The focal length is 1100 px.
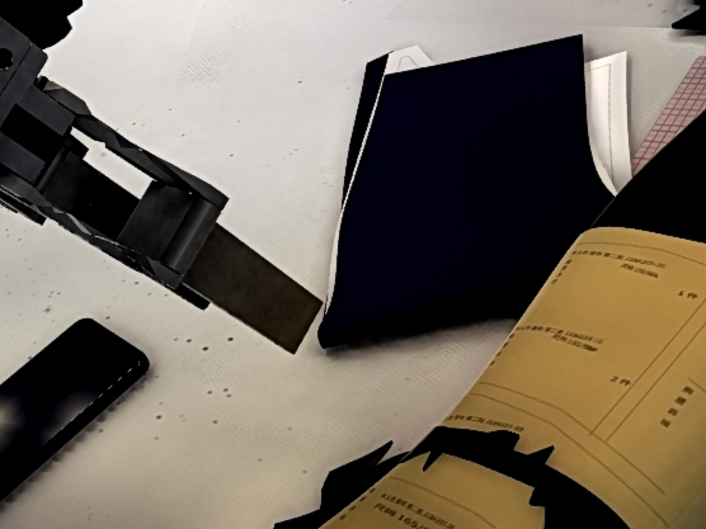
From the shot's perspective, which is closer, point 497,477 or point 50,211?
point 50,211

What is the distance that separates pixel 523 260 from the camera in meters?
0.55

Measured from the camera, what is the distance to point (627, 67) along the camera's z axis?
67.9cm

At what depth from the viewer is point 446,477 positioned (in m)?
0.40

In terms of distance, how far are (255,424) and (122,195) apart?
0.654 ft

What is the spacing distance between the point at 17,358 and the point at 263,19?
1.255 feet

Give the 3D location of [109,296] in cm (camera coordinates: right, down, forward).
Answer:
(-15.3, 2.0, 68.5)

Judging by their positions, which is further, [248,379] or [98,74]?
[98,74]

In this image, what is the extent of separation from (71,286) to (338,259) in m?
0.20

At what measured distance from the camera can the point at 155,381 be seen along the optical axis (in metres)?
0.61

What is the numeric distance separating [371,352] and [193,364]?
0.11 metres

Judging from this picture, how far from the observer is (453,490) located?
1.303 ft

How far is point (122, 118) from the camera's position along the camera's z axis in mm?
866

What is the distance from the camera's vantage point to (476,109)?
0.68m

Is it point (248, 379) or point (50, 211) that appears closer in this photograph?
point (50, 211)

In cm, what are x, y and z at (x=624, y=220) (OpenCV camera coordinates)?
(11.7, -1.9, 47.7)

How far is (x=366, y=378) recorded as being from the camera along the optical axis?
552 millimetres

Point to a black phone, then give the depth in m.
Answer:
(62, 395), 0.610 m
